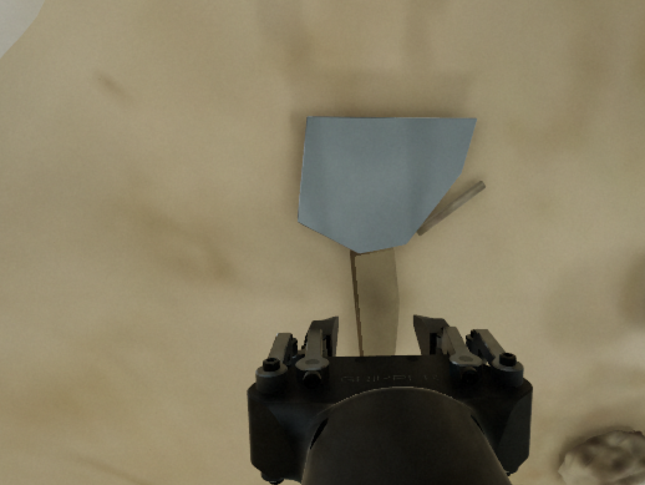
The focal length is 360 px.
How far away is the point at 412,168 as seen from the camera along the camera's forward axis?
0.673ft

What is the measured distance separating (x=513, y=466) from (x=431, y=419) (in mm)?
54

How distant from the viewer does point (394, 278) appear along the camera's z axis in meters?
0.231

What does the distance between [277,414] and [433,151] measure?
160 millimetres

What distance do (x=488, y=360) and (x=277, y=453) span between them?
0.255 ft

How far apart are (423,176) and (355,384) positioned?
0.134 metres

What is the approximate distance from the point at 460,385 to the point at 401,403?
0.041 meters

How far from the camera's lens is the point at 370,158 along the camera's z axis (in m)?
0.204

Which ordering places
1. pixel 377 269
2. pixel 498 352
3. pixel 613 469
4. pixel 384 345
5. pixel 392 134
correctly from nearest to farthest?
pixel 498 352 → pixel 392 134 → pixel 377 269 → pixel 384 345 → pixel 613 469

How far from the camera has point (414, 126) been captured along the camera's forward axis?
19.7 cm

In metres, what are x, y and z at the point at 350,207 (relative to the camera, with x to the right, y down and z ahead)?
(0.018, -0.021, 0.214)

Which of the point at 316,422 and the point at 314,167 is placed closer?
the point at 316,422

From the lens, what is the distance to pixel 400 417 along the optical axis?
2.91 inches

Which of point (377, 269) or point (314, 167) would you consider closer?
point (314, 167)

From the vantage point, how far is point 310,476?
73 millimetres

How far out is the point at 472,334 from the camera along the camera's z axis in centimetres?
15.2

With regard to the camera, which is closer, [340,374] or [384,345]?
[340,374]

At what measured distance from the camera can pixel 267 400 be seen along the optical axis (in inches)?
4.31

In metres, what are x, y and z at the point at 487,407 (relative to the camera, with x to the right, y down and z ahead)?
(0.048, 0.048, 0.097)

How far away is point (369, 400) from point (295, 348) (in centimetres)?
8.1

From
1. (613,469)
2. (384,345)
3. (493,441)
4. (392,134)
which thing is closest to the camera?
(493,441)

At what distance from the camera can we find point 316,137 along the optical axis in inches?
7.89

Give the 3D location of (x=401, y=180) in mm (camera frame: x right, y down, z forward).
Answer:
(47, -37, 208)
